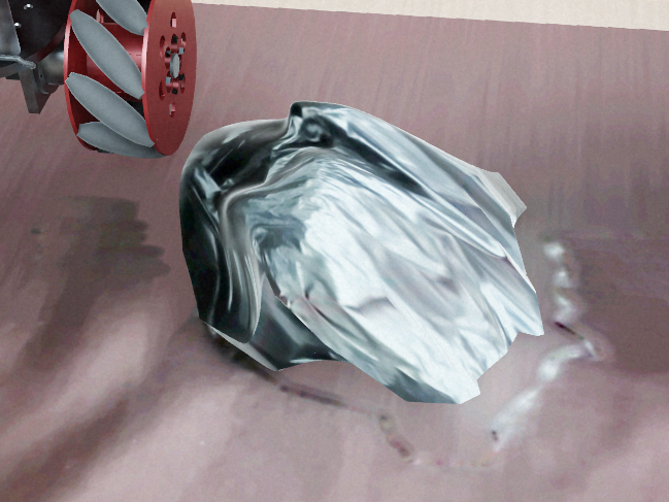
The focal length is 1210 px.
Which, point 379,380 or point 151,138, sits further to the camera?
point 151,138

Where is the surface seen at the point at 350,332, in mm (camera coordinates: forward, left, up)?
(884, -12, -59)

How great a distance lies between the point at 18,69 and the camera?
1.061 meters

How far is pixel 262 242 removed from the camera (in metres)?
0.907

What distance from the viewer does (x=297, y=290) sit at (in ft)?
2.869

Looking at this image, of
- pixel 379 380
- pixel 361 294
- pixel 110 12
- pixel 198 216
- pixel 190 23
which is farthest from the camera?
pixel 190 23

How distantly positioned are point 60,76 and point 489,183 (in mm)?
417

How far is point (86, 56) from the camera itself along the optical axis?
111.3cm

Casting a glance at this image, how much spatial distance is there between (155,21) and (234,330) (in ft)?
0.971

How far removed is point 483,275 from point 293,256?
16.6 cm

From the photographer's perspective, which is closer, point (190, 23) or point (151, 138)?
point (151, 138)

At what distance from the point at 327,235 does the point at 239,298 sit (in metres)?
0.125

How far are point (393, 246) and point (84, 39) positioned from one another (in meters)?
0.354

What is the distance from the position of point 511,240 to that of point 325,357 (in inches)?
7.61

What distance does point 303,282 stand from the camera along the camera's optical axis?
875 millimetres

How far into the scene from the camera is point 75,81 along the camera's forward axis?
107.0 cm

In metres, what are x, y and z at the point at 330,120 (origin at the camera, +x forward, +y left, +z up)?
(0.969, 0.003, 0.105)

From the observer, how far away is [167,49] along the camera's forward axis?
1.128m

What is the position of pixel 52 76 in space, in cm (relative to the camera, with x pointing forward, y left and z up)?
(114.2, 26.4, 16.3)

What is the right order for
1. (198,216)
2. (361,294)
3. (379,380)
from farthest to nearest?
(198,216), (379,380), (361,294)

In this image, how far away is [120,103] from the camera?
1083 millimetres

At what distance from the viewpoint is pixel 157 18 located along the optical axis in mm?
1081

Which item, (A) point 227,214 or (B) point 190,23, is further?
(B) point 190,23
